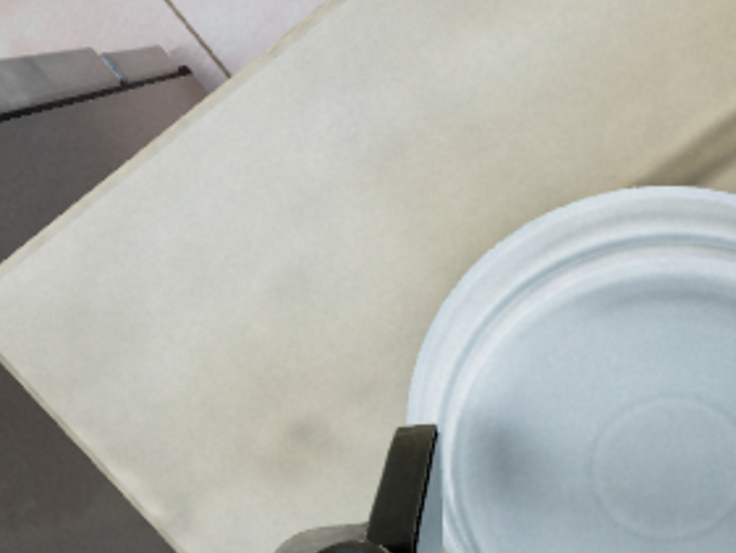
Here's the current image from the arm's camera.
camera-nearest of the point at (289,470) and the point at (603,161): point at (603,161)
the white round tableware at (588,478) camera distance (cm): 17.0
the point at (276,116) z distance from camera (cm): 17.6
